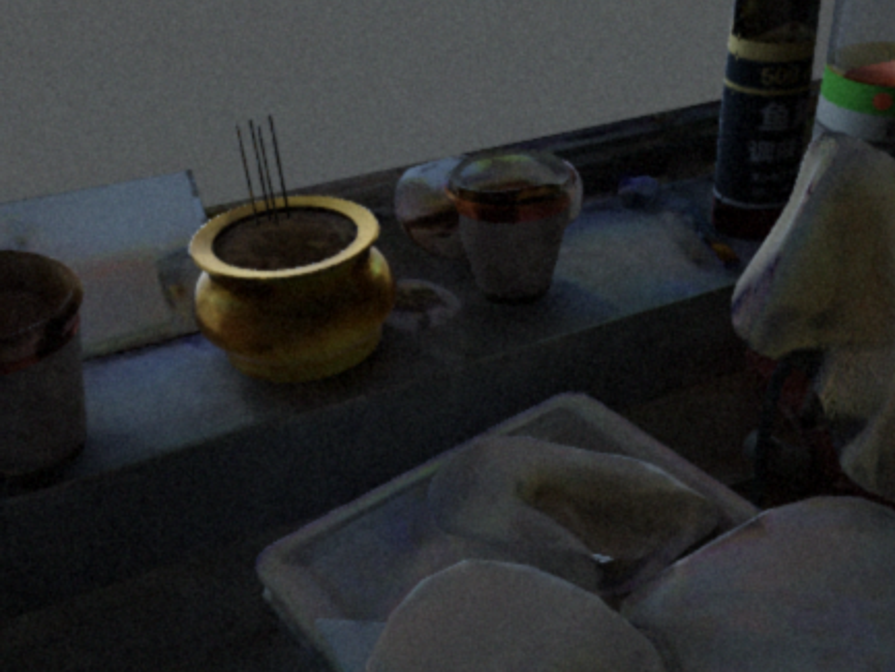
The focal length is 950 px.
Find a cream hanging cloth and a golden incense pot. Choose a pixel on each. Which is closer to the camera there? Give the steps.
Cream hanging cloth: pixel (877, 298), depth ≈ 41.0 cm
Golden incense pot: pixel (304, 276), depth ≈ 49.5 cm
Comparison: 41.0 < 49.5
Answer: cream hanging cloth
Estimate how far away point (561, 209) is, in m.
0.56
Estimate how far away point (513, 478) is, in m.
0.41
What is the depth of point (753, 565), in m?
0.39
